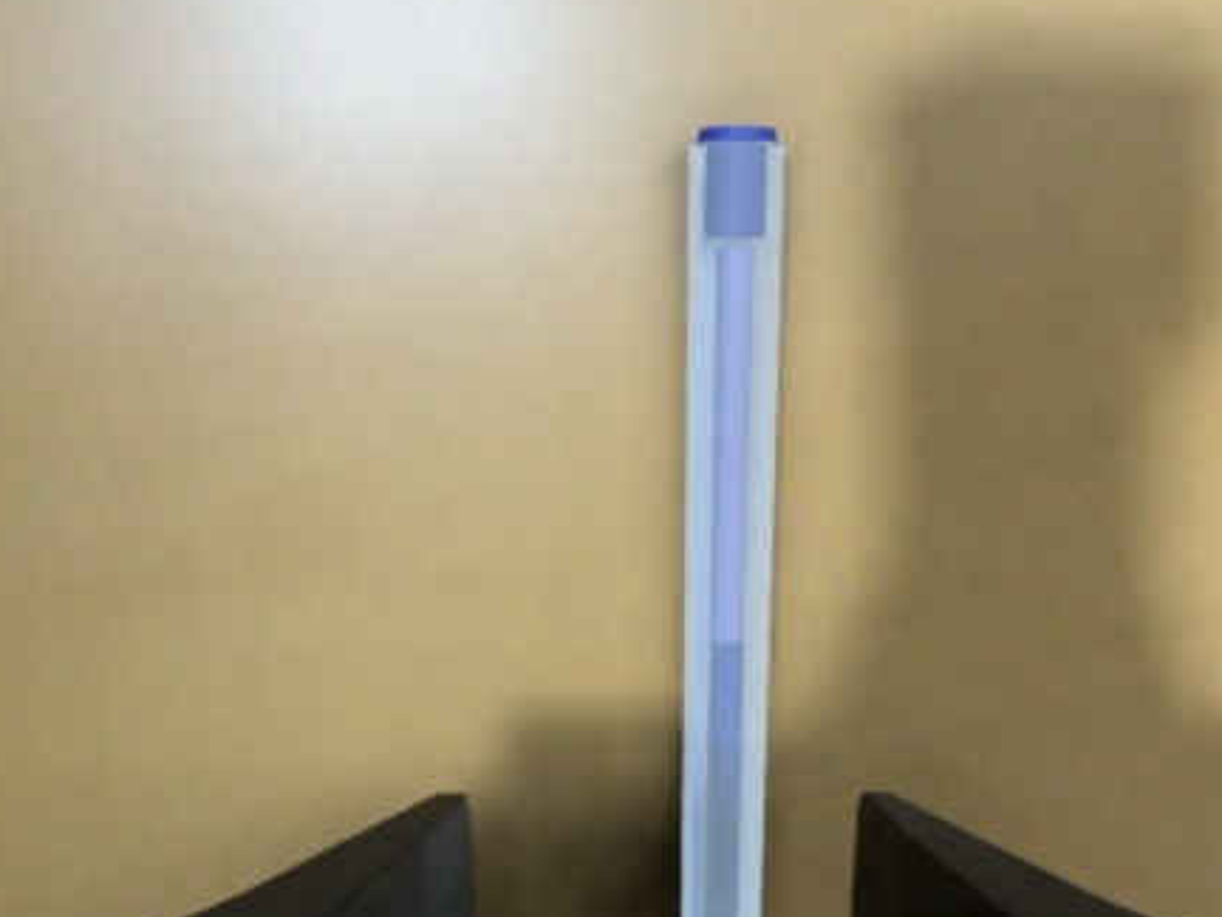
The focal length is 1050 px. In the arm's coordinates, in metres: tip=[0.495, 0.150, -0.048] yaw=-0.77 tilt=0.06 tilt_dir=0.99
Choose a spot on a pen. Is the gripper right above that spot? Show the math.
Pen: at (745, 295)
Spot straight below the gripper: (665, 765)
Gap right in the picture ≈ 0.006 m
Gap up in the picture ≈ 0.048 m
Picture right, in the arm's axes = (cos(yaw), sin(yaw)) = (cos(-0.77), sin(-0.77)) = (0.718, -0.696)
Picture up, in the arm's axes = (-sin(yaw), cos(yaw)) = (0.696, 0.718)
Move = gap right * picture right + gap up * picture up = 0.006 * (0.718, -0.696) + 0.048 * (0.696, 0.718) = (0.038, 0.030) m
Target = tip + move = (0.495, 0.150) + (0.038, 0.030) = (0.533, 0.180) m
Distance to move = sqrt(0.038^2 + 0.030^2) = 0.048 m
Lined up (within 0.02 m)? 0.048 >= 0.02, so no
